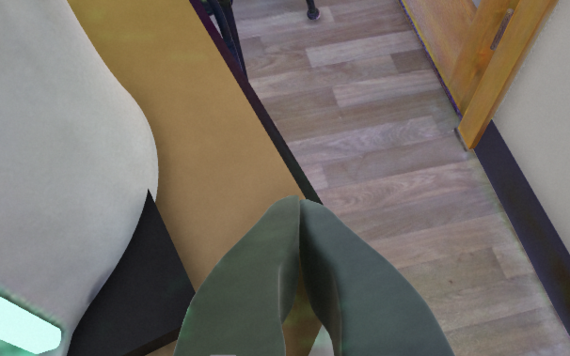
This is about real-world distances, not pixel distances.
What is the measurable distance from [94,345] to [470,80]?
1.10m

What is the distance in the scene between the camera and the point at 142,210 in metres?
0.18

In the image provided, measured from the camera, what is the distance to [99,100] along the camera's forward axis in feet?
0.51

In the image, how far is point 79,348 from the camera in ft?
0.52

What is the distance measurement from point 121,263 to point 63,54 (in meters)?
0.07

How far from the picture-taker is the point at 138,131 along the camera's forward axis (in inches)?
7.41

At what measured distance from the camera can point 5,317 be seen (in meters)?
0.13

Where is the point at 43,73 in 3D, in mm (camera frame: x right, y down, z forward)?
(-58, -25, 126)

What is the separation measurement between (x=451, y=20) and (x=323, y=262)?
1.15 m

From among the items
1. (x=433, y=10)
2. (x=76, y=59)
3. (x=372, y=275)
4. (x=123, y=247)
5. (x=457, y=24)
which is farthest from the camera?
(x=433, y=10)

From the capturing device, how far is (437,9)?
1.21m

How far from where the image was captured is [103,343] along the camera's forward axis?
0.16 m

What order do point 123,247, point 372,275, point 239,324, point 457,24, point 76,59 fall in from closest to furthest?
point 239,324, point 372,275, point 76,59, point 123,247, point 457,24

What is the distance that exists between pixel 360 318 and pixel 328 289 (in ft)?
0.09

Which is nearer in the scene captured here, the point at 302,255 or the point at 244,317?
the point at 244,317

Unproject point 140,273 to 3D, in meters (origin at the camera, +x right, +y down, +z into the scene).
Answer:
(-0.047, 0.031, 0.169)

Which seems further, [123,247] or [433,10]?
[433,10]

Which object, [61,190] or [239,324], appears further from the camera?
[61,190]

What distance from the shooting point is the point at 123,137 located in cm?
17.2

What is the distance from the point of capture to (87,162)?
149 millimetres

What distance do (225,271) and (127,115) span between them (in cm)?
8.5

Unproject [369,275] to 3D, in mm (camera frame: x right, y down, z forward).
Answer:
(19, 22, 121)

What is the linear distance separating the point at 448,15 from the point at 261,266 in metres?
1.17
